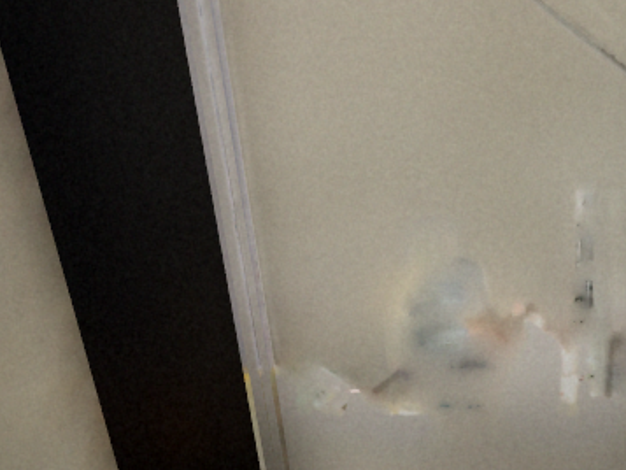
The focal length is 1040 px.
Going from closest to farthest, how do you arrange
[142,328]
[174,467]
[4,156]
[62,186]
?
[4,156]
[62,186]
[142,328]
[174,467]

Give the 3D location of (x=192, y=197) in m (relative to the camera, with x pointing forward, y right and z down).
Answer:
(0.664, -0.075, -0.023)

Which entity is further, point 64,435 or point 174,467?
point 174,467

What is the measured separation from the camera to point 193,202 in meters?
0.67

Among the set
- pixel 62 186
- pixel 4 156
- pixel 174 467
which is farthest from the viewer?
pixel 174 467

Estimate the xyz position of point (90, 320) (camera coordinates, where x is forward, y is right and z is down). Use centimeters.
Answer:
(72.9, -15.2, 5.8)

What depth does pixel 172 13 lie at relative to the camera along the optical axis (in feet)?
1.97

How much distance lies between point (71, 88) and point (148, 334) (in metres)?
0.18

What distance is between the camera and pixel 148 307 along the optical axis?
28.18 inches

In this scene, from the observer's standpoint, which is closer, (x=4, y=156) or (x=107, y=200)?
(x=4, y=156)

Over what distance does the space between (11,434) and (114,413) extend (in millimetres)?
142

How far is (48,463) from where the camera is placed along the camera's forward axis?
2.242 ft

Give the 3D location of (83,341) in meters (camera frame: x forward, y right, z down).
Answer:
(0.740, -0.159, 0.074)

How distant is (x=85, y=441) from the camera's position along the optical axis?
0.74 meters

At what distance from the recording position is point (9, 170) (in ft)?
2.09

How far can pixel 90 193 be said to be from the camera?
0.67m

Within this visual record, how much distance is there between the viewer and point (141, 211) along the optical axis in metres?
0.68

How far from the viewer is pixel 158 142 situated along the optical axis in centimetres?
64.6

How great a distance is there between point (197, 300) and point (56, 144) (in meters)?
0.14

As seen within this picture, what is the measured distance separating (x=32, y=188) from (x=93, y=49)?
0.337 ft

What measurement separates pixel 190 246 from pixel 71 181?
0.08 meters

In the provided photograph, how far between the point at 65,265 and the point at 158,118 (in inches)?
5.28

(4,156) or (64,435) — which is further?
(64,435)
